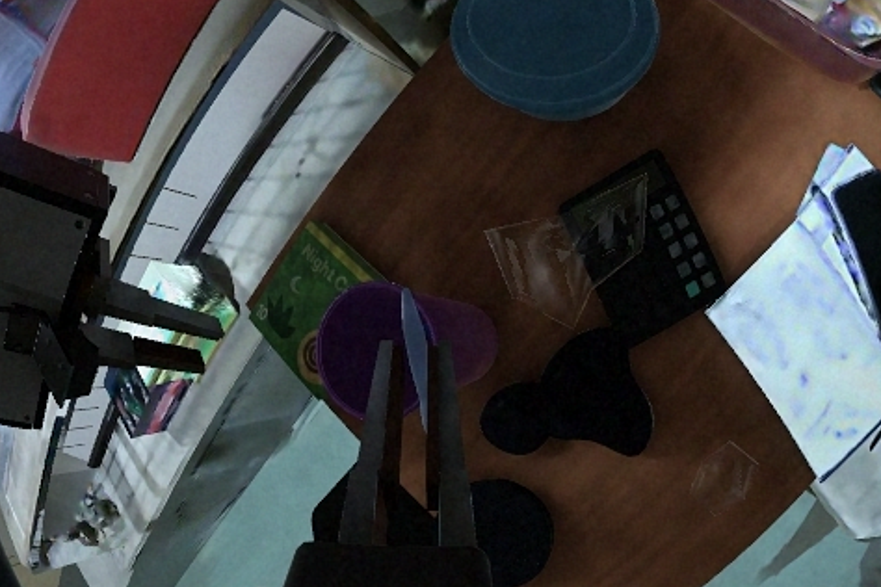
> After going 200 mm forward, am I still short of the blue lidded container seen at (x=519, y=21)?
yes
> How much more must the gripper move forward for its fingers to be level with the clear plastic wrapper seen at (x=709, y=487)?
approximately 66 mm
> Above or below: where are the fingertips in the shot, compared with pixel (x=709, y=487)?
above
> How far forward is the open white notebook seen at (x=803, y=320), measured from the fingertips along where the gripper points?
approximately 142 mm
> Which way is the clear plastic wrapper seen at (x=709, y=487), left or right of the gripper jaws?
right
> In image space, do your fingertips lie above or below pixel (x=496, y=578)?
above
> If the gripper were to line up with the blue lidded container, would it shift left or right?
right
